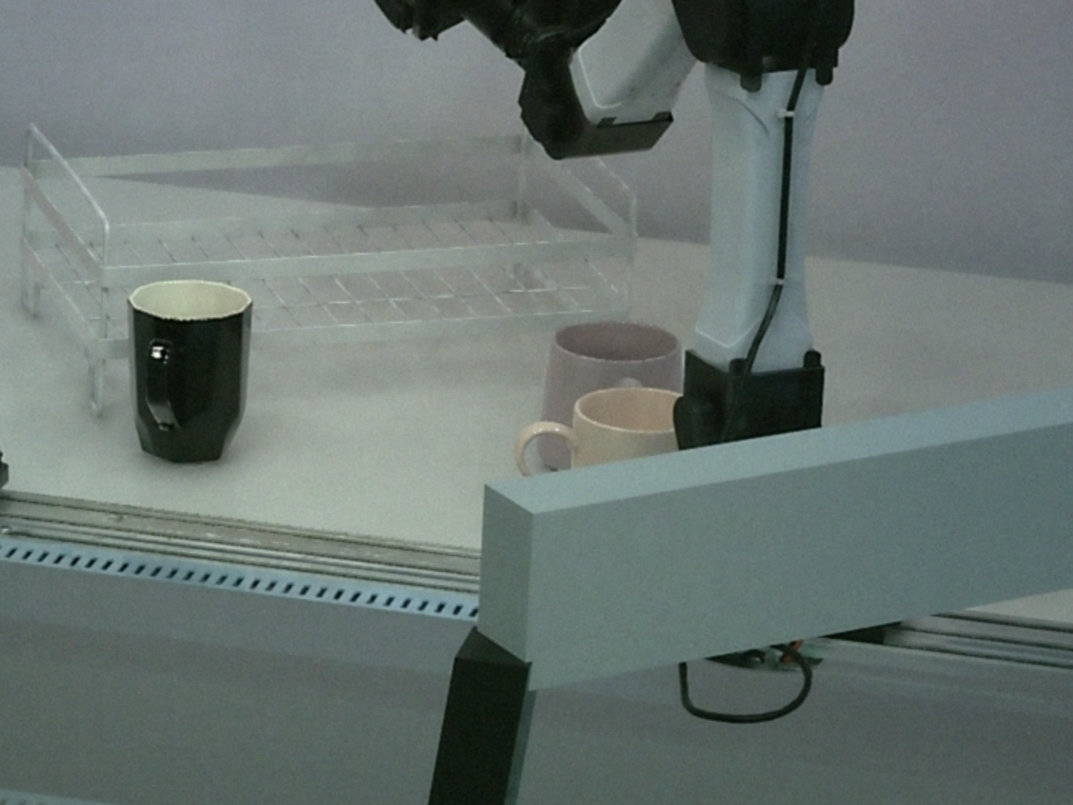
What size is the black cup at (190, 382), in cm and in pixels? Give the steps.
Physical size ≈ 13.2 cm
Endpoints: (190, 280), (190, 465)
Size in the image = 465 - 280 = 185 px
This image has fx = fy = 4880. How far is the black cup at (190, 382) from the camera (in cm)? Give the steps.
Distance = focal length · physical size / size in the image = 4880 · 13.2 / 185 = 348.2 cm
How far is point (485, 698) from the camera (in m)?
2.286
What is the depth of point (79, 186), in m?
3.459
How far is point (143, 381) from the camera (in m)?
3.328
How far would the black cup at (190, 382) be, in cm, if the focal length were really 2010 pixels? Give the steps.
Distance = focal length · physical size / size in the image = 2010 · 13.2 / 185 = 143.4 cm
